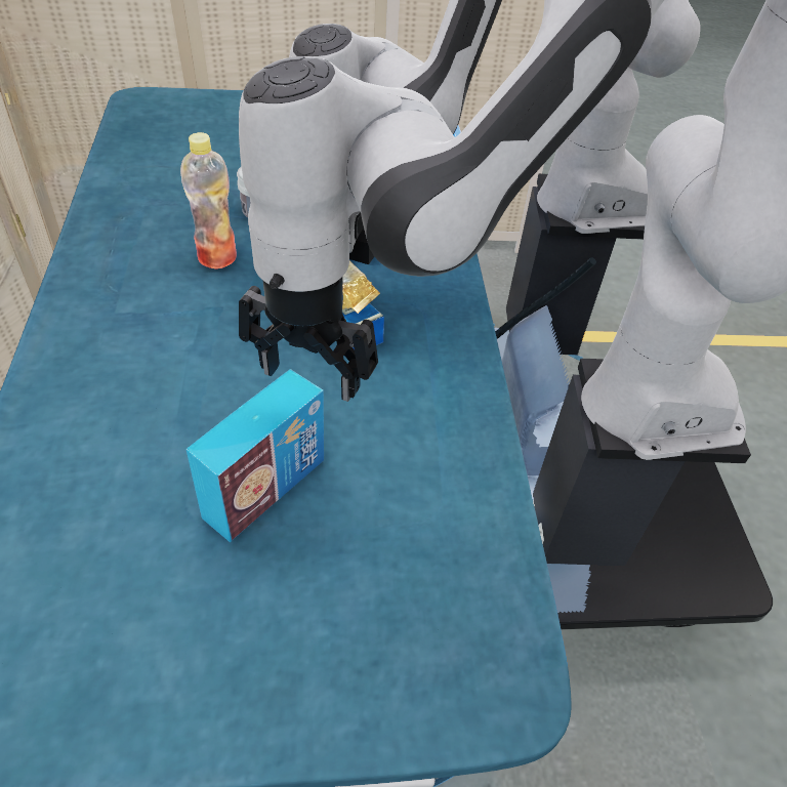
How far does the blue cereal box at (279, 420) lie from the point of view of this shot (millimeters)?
840
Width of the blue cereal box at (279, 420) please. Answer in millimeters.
192
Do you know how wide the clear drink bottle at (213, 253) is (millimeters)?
57
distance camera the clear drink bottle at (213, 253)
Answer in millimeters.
1196
